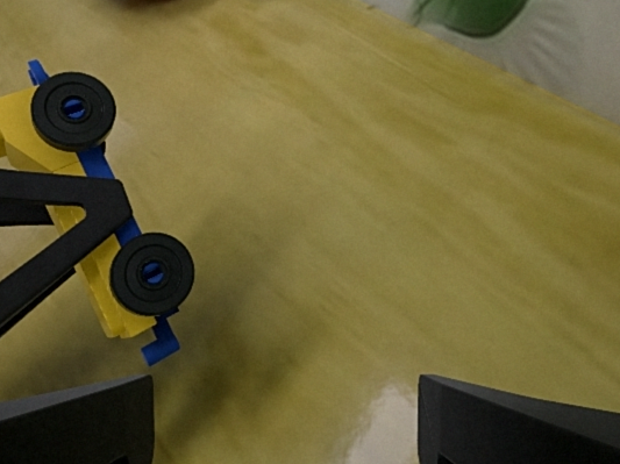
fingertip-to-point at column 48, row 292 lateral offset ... Left: 4in
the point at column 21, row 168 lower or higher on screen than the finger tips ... Higher
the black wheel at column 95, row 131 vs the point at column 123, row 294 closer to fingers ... The point at column 123, row 294
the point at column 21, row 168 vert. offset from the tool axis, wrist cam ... Up: 1in
